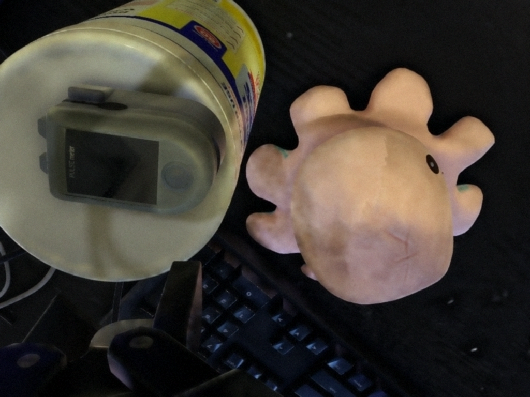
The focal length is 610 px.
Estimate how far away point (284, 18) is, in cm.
42.0
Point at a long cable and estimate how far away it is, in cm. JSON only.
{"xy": [33, 289], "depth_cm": 52.7}
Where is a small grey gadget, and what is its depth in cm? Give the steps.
Location: (123, 136)
Edges: (44, 138), (221, 162)
Size in pixels = √((221 − 44)² + (162 − 138)²) = 179 px
True size ≈ 6.0 cm
Depth = focal length × true size / size in pixels = 610 × 6.0 / 179 = 20.4 cm
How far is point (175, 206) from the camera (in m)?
0.21
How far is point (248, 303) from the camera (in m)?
0.48
